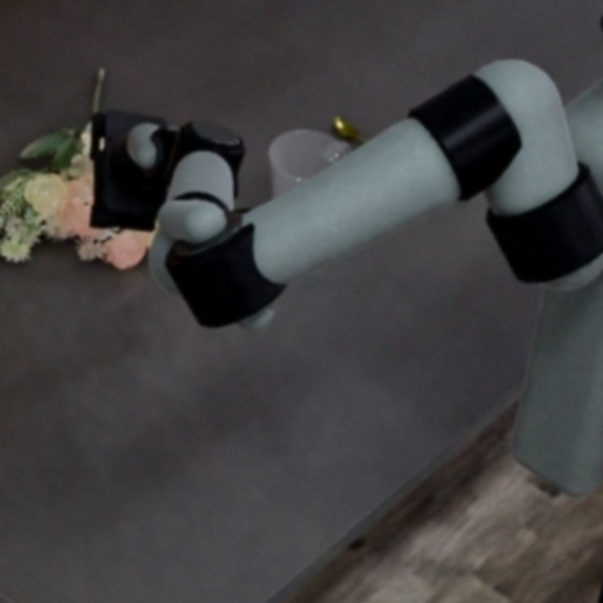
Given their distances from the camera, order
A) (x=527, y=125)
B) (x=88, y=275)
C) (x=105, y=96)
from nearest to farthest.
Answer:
(x=527, y=125)
(x=88, y=275)
(x=105, y=96)

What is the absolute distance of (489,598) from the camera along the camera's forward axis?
342.9 centimetres

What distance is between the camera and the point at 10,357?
2604 millimetres

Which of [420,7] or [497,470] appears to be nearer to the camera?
[420,7]

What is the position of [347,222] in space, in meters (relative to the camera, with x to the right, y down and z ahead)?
(0.037, -0.063, 2.103)

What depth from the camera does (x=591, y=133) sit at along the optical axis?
2.203 metres

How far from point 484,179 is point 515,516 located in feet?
4.856

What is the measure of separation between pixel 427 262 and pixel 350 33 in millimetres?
389

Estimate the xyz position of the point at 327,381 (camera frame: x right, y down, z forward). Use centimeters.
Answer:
(2.6, 8.0, 261.7)

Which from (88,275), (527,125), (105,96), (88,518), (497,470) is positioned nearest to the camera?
(527,125)

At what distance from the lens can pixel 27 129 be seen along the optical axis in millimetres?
2857

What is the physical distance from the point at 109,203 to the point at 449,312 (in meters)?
0.393

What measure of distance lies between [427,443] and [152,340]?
11.76 inches

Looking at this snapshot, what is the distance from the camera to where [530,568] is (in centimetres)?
347.3

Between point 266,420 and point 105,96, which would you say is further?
point 105,96

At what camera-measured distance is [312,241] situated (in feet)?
6.906

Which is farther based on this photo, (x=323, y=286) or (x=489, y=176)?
(x=323, y=286)

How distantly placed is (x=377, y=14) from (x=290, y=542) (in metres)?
0.828

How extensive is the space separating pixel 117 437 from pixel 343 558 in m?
0.971

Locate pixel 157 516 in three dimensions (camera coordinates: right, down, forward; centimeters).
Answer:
(-13.5, 20.2, 246.8)

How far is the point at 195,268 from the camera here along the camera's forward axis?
6.901 ft

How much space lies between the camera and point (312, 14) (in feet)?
10.006

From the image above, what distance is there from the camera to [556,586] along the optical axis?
3455 millimetres
